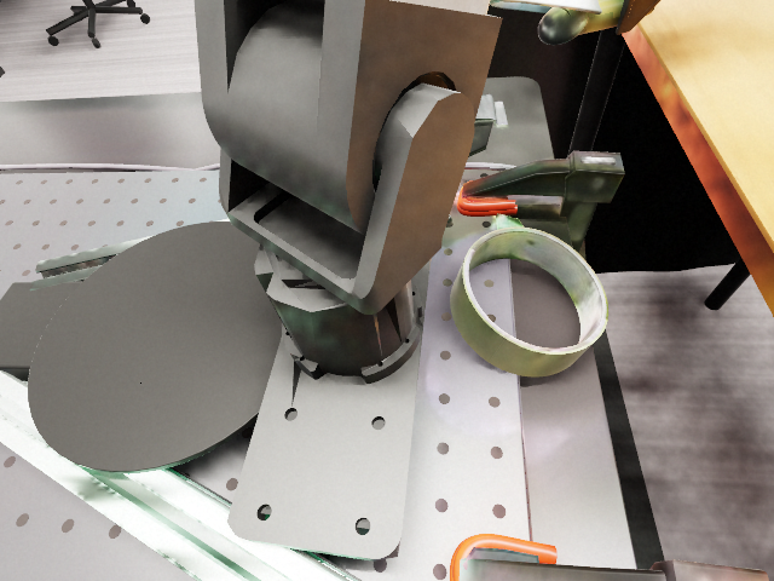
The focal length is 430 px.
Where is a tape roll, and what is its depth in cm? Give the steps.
Position in the image: (500, 354)
Opposite edges: (466, 254), (586, 349)
Size in the image = √((586 − 466)² + (349 − 254)²) = 153 px
Physical size ≈ 7.8 cm
Distance = focal length × physical size ÷ size in the image = 430 × 7.8 ÷ 153 = 21.9 cm
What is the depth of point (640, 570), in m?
0.152
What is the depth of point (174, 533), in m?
0.179
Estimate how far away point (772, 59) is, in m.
0.371
